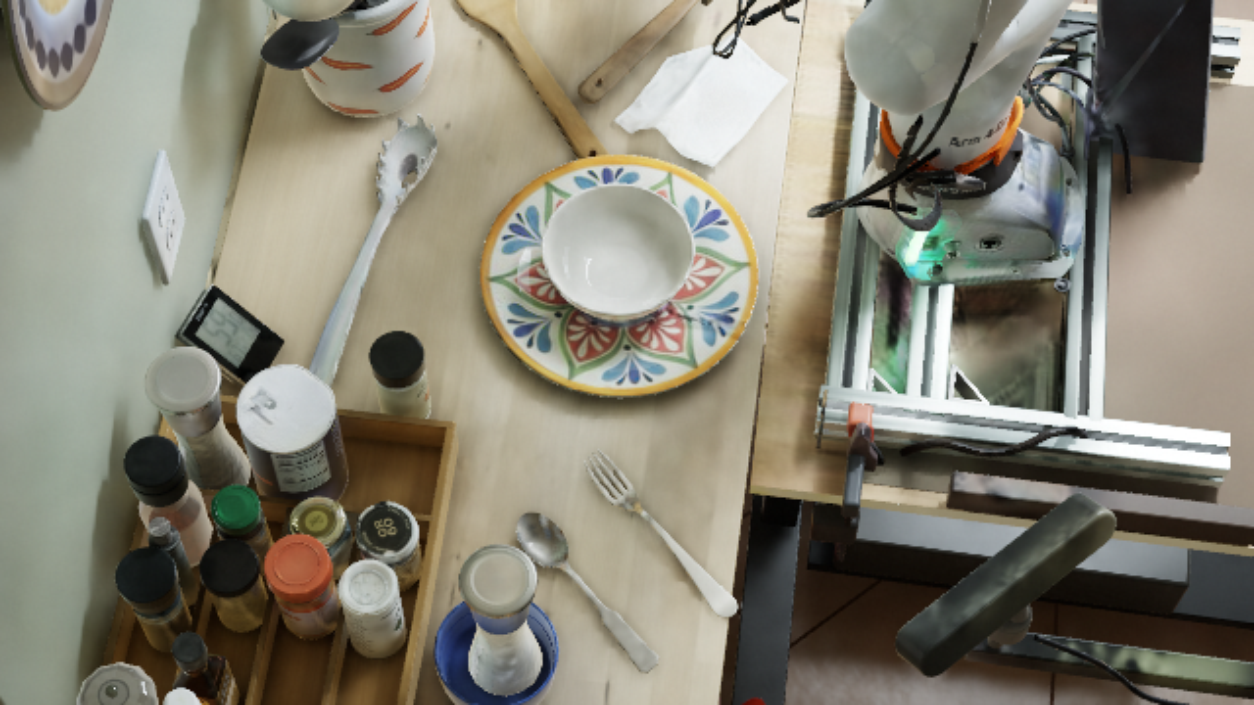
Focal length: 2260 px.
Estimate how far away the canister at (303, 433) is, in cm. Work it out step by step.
Real span: about 8.2 cm
Edges: (245, 445), (339, 426)
Span in pixels = sqrt((339 - 245)^2 + (445 - 426)^2) = 96 px
Depth = focal length * real span / span in pixels = 2260 * 8.2 / 96 = 193.0 cm
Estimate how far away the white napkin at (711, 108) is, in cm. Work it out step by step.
Real span: about 11.3 cm
Edges: (662, 66), (743, 136)
Span in pixels = sqrt((743 - 662)^2 + (136 - 66)^2) = 107 px
Depth = focal length * real span / span in pixels = 2260 * 11.3 / 107 = 238.7 cm
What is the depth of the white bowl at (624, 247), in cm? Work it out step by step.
Real span: about 14.6 cm
Edges: (540, 251), (695, 251)
Span in pixels = 695 - 540 = 155 px
Depth = focal length * real span / span in pixels = 2260 * 14.6 / 155 = 212.9 cm
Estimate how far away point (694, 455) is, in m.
2.10
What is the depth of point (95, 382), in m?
1.84
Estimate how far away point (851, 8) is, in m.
2.40
